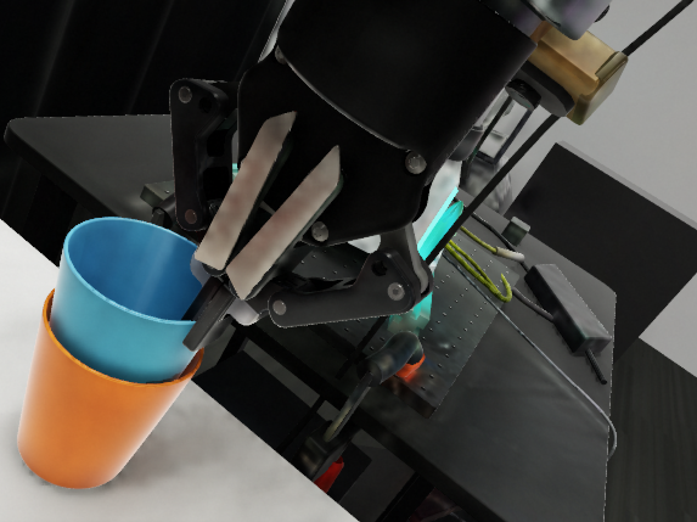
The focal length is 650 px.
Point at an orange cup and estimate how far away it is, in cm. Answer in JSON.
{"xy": [90, 414], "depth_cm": 28.4}
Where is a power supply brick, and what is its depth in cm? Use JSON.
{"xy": [571, 327], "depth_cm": 78.6}
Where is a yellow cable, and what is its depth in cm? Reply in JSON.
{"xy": [482, 281], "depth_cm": 76.3}
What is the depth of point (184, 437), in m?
0.384
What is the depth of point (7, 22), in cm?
115.9
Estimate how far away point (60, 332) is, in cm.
27.9
